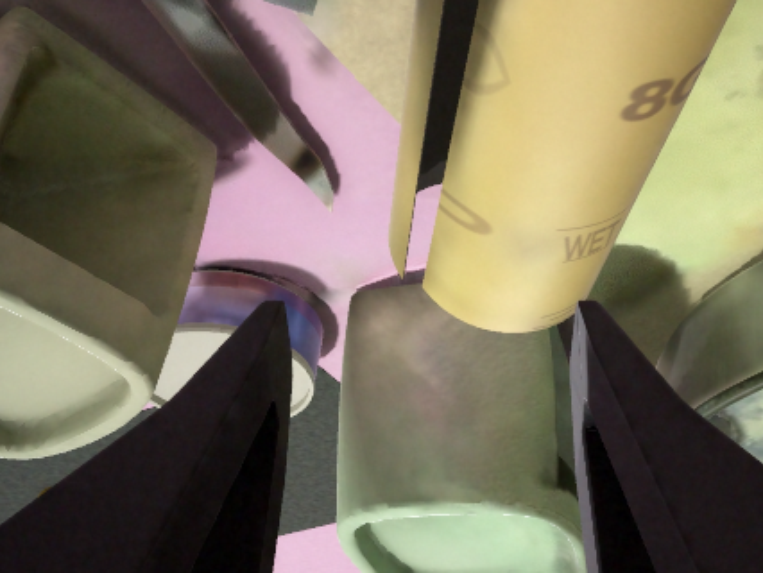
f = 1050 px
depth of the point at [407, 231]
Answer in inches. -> 11.9 inches.
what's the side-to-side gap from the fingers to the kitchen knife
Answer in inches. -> Left: 2.2 inches.
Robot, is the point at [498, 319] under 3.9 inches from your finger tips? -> No.
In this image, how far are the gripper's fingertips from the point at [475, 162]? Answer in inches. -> 4.7 inches.
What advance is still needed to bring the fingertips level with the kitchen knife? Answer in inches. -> 6.6 inches.
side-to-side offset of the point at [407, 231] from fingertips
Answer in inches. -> Left: 0.4 inches.
